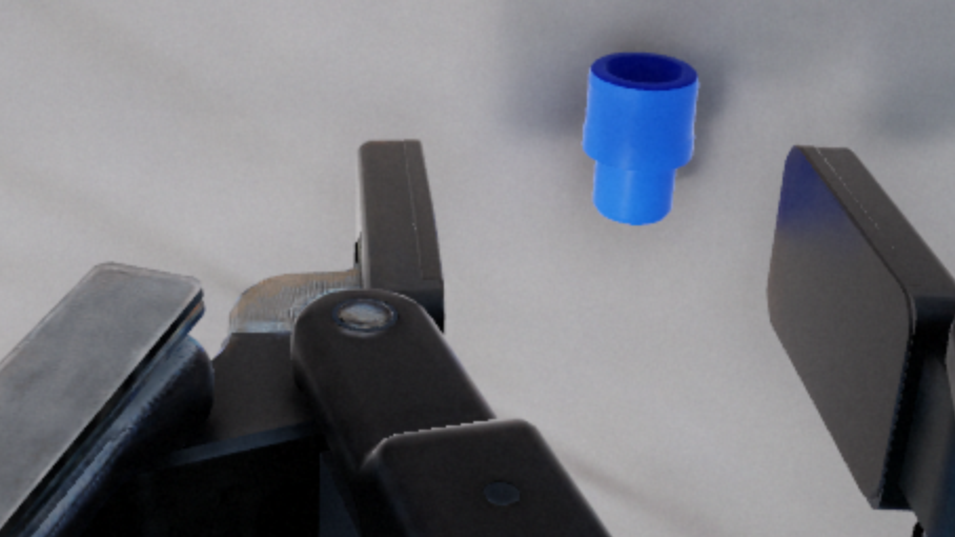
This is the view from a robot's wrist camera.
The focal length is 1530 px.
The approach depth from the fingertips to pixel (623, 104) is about 14 mm.
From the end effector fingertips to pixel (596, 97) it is 19 mm.
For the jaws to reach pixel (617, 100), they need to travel 5 mm right, 8 mm up and 15 mm forward.
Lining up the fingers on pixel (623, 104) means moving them 5 mm right and 8 mm up.
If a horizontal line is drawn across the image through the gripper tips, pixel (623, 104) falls above it.
